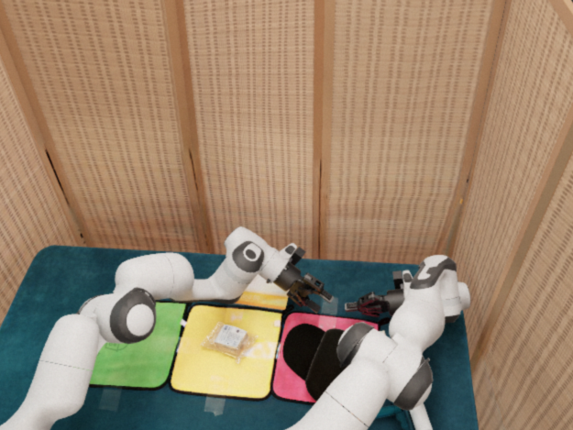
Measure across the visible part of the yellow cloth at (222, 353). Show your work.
Physical size ≈ 29.3 cm
Edges: (176, 344), (272, 364)
Size in the image = √((272 - 176)² + (364 - 344)²) = 98 px
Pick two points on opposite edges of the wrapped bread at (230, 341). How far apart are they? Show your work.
Physical size ≈ 12.7 cm
Edges: (210, 331), (248, 350)
Size in the image = √((248 - 210)² + (350 - 331)²) = 42 px
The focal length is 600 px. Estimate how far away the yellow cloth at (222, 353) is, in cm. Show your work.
Depth = focal length × physical size / size in the image = 600 × 29.3 / 98 = 179.4 cm
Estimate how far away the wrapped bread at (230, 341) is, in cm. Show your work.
Depth = focal length × physical size / size in the image = 600 × 12.7 / 42 = 181.4 cm
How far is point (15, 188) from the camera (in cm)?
202.5
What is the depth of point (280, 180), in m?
1.970
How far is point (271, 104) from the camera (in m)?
1.747
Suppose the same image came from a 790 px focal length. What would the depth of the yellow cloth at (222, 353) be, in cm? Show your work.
Depth = focal length × physical size / size in the image = 790 × 29.3 / 98 = 236.2 cm
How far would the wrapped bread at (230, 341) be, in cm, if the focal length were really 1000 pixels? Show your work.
Depth = focal length × physical size / size in the image = 1000 × 12.7 / 42 = 302.4 cm
